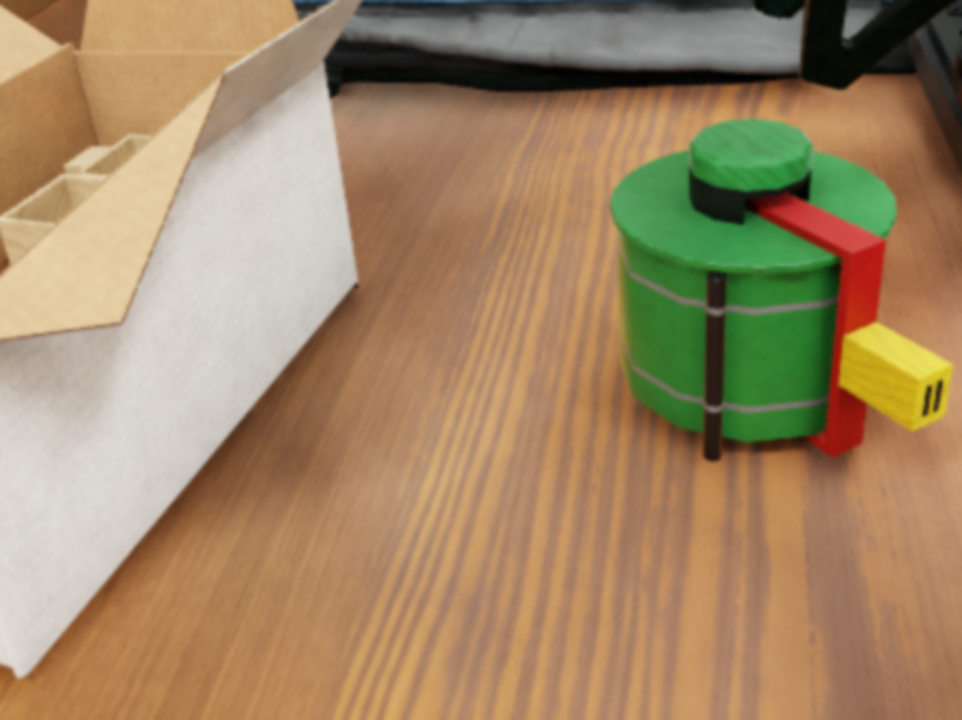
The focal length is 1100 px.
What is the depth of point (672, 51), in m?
0.687
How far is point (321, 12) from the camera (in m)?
0.387
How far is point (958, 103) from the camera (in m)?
0.573
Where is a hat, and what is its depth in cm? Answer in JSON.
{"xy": [696, 206], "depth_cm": 38.4}
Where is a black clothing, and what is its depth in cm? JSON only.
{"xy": [363, 73], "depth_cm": 77.9}
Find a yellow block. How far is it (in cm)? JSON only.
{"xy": [906, 393], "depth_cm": 33.7}
